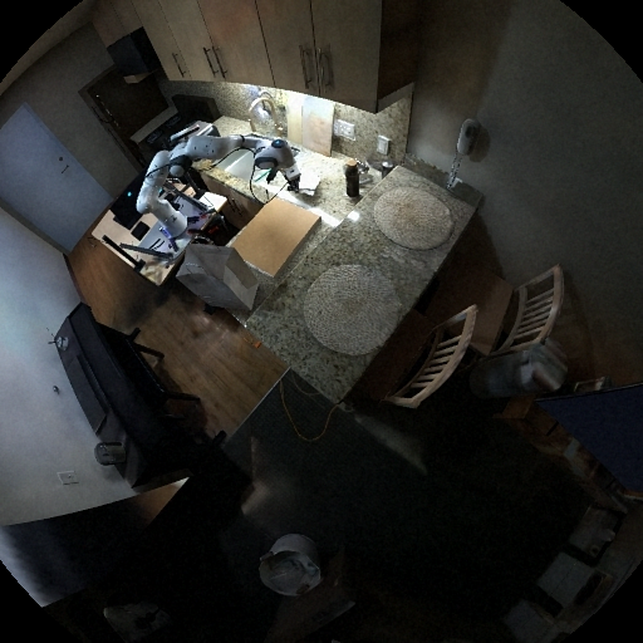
When the cabinet door seen at (x=353, y=21) and pixel (x=270, y=412) are compared by camera distance, the farther is pixel (x=270, y=412).
In this photo, of the paper bag seen at (x=220, y=268) and the chair seen at (x=472, y=279), the more distant one is the chair.
By my estimate, the round woven placemat seen at (x=364, y=307) is 1.07 meters from the camera.
